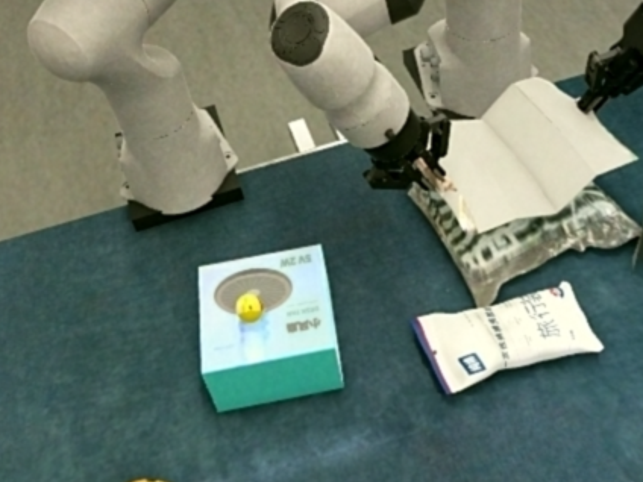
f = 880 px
Which of the white packet at (x=492, y=331) or the surface at (x=279, y=203) is the shorter distance from the camera? -> The white packet at (x=492, y=331).
How far away from the viewer does the surface at (x=96, y=423) sit? No need to be exact. -> About 1.1m.
farther from camera: the surface at (x=416, y=369) or the surface at (x=301, y=129)? -> The surface at (x=301, y=129).
Taking the surface at (x=20, y=350) as the closer one, how much farther is the surface at (x=102, y=158)? No need to be exact. -> About 1.3m.
How far is the white packet at (x=492, y=331) from the surface at (x=301, y=129)? No need to be exact. -> About 0.6m.
Can you measure the surface at (x=20, y=350) to the surface at (x=87, y=212)? No need to be exact. -> About 1.2m.
How far does the surface at (x=87, y=212) lie from the point of view of this shot? No need to be exact. -> About 2.4m.
